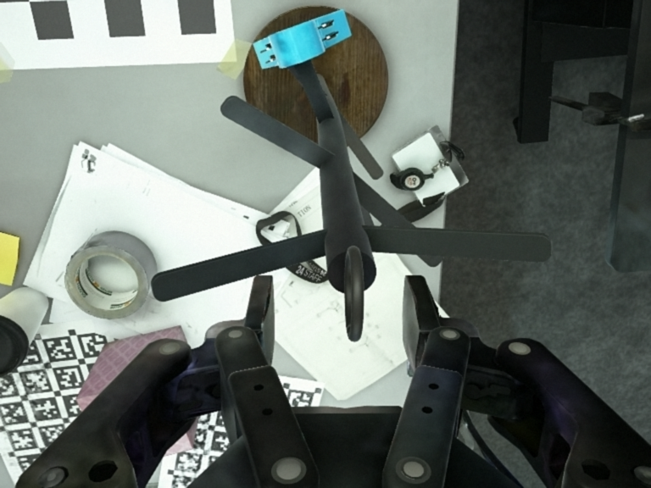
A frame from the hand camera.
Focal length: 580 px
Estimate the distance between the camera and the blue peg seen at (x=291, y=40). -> ~367mm
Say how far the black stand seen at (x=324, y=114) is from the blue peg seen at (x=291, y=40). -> ~73mm
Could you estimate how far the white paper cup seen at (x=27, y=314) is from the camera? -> ~717mm
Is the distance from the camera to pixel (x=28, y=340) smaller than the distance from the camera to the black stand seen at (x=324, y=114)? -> No
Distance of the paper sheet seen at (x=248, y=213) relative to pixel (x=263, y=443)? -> ~635mm
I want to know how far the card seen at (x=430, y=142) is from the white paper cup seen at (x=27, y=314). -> ~540mm
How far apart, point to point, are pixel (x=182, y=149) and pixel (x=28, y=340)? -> ~292mm
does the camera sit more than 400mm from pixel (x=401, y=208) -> Yes
